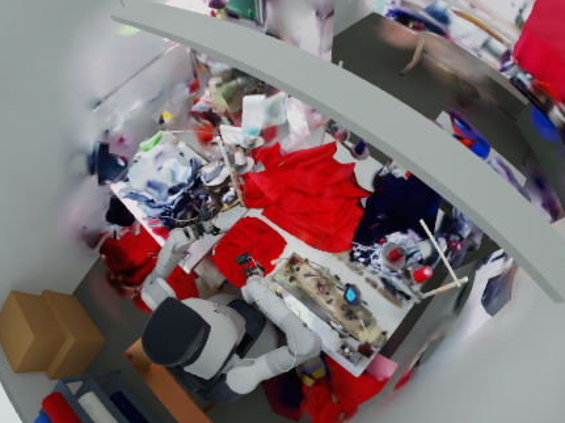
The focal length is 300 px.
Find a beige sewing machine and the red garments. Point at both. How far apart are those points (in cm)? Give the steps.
Beige sewing machine: pixel (328, 305), depth ≈ 125.0 cm
Red garments: pixel (302, 174), depth ≈ 146.7 cm
Gap across the image ≈ 62.7 cm
Depth gap = 146.7 - 125.0 = 21.7 cm
Total distance = √(gap across the image² + depth gap²) = √(62.7² + 21.7²) = 66.3 cm
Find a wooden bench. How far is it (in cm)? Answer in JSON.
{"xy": [176, 397], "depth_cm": 159.4}
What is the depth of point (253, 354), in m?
1.77
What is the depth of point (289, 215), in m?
1.55
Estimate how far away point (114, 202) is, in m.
1.96
